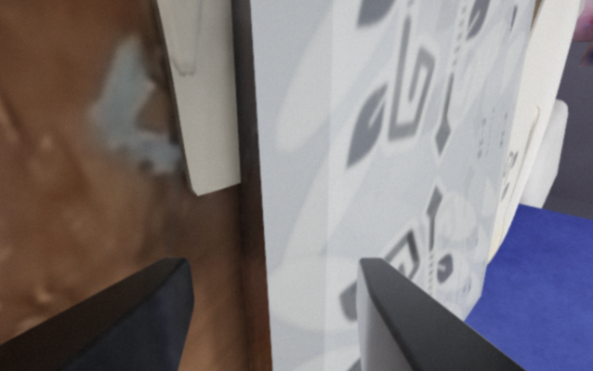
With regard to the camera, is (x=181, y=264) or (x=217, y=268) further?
(x=217, y=268)

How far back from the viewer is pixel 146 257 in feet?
0.363

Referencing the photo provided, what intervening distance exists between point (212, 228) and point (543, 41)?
12.56 inches

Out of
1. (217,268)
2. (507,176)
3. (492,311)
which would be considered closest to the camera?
(217,268)

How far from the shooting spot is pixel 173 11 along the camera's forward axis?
3.85 inches

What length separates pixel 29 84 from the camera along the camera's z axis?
0.082m

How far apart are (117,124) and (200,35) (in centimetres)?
3.0

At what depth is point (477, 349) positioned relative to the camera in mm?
42

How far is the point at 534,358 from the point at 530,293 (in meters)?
0.211

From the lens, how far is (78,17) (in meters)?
0.085

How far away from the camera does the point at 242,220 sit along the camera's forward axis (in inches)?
5.20

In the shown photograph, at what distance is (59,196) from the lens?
9.1 cm

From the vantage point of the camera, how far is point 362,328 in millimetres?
63

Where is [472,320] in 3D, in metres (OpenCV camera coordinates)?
(0.497, 0.380, 1.141)

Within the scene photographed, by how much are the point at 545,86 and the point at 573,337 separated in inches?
37.75

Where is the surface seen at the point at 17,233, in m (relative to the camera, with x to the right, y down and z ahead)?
(-0.056, 0.010, 0.086)

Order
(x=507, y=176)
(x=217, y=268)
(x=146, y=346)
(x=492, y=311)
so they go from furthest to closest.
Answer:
(x=492, y=311) > (x=507, y=176) > (x=217, y=268) > (x=146, y=346)

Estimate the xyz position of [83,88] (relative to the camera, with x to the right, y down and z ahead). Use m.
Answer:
(-0.045, -0.020, 0.089)

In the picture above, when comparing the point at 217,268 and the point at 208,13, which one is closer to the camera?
the point at 208,13

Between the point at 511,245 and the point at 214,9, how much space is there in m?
1.441

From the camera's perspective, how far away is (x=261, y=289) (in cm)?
13.5

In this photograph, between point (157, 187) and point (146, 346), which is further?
point (157, 187)
